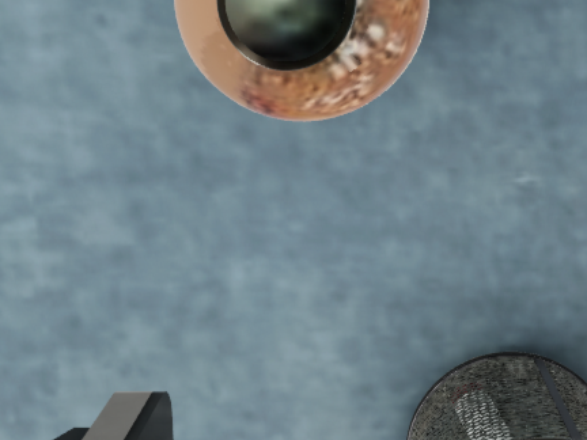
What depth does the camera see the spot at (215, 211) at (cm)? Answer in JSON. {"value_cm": 44.0}
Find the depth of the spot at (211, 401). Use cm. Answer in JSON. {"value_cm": 45.7}
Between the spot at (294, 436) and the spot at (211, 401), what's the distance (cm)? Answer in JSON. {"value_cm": 3.6}
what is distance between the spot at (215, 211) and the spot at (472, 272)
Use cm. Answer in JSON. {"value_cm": 10.3}
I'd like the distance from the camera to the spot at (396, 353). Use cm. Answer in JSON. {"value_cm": 44.7}
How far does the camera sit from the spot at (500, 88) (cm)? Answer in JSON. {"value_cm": 42.1}
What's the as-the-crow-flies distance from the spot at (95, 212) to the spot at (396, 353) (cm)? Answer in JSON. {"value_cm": 13.0}
